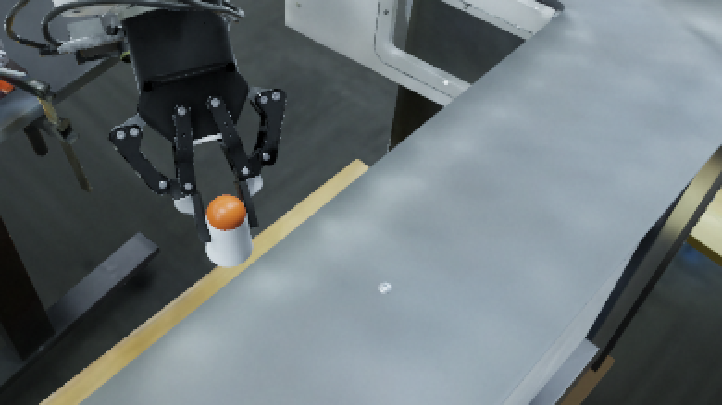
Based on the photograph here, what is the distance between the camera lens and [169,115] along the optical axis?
602 millimetres

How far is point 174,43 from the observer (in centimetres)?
57.4

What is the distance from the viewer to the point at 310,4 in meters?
0.773

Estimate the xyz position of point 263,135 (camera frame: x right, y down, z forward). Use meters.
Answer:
(-0.077, -0.053, 0.647)

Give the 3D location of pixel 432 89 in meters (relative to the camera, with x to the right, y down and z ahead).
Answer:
(0.065, -0.104, 0.757)

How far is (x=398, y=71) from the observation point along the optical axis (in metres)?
0.762

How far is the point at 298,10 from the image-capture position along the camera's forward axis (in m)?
0.787

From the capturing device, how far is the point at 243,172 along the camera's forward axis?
622mm

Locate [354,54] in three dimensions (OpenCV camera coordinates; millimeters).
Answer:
(-7, -143, 785)

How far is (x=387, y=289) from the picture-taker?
1.512 ft

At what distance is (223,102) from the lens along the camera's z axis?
1.993 ft

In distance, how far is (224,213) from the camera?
1.993 feet
